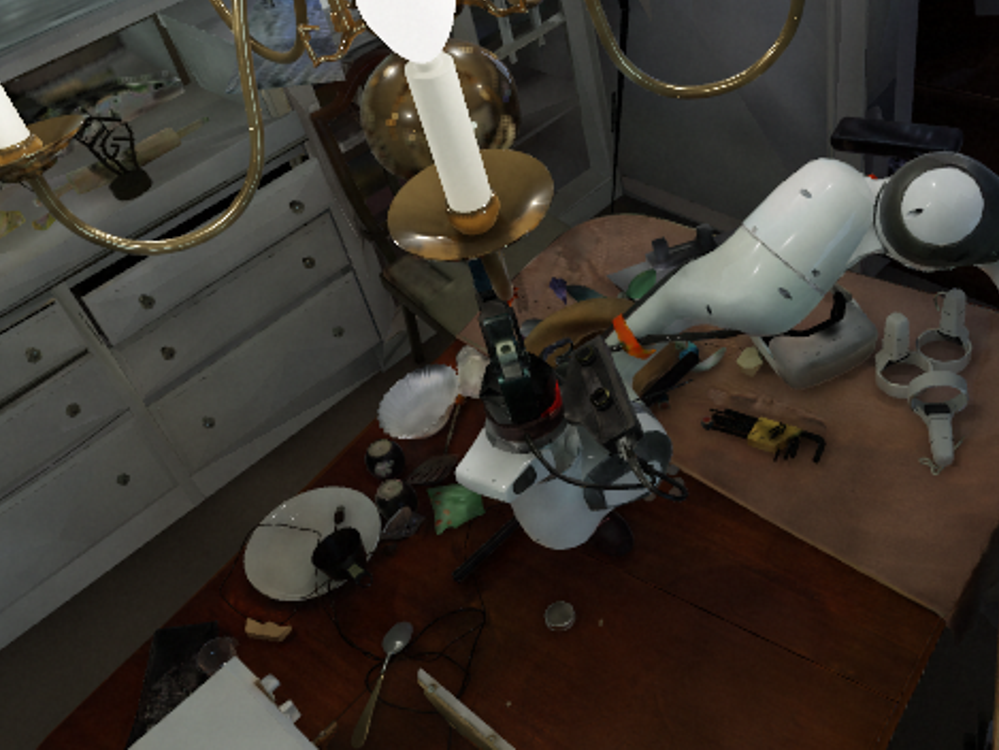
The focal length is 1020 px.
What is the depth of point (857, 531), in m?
1.51
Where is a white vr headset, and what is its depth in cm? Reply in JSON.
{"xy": [840, 356], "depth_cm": 167.8}
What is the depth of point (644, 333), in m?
1.10
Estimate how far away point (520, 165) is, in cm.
52.2
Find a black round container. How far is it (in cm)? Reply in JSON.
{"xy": [341, 548], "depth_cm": 158.9}
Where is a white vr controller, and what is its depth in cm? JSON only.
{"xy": [955, 320], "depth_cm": 168.1}
